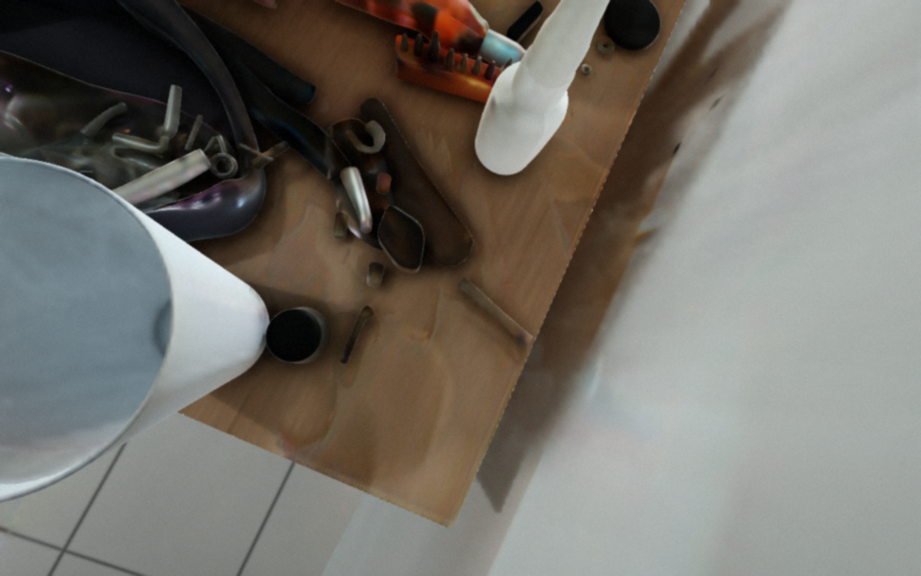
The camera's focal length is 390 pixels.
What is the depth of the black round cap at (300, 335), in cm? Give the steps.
Physical size ≈ 3.1 cm
Edge pixels: (265, 335), (330, 335)
Size in the image = 330 - 265 = 65 px
Distance = focal length · physical size / size in the image = 390 · 3.1 / 65 = 18.6 cm
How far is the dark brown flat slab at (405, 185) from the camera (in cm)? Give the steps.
Physical size ≈ 2.3 cm
Edge pixels: (392, 195), (425, 172)
Size in the image = √((425 - 392)² + (195 - 172)²) = 40 px
Distance = focal length · physical size / size in the image = 390 · 2.3 / 40 = 22.4 cm
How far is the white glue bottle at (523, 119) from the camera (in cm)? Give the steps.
Physical size ≈ 3.6 cm
Edge pixels: (488, 98), (552, 136)
Size in the image = √((552 - 488)² + (136 - 98)²) = 74 px
Distance = focal length · physical size / size in the image = 390 · 3.6 / 74 = 19.0 cm
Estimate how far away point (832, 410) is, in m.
0.110
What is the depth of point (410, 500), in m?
0.205
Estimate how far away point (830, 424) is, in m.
0.109
